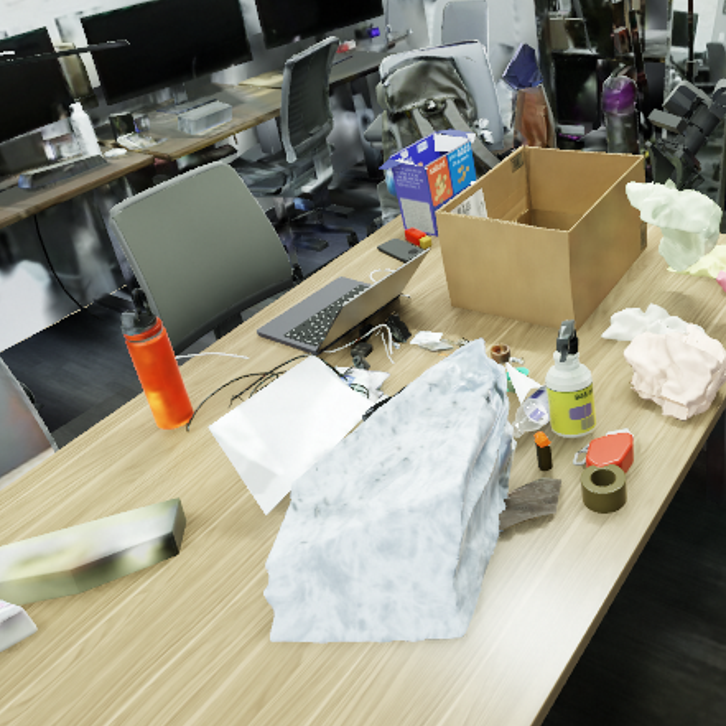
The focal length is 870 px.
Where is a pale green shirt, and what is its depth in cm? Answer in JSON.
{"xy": [682, 226], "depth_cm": 183.6}
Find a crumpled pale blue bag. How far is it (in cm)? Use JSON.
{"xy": [353, 570], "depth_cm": 134.8}
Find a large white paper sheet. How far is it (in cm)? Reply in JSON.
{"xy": [287, 445], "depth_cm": 166.3}
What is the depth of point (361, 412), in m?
1.785
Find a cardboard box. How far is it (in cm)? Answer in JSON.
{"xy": [512, 237], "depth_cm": 198.2}
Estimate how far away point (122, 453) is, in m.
1.834
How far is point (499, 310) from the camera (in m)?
2.120
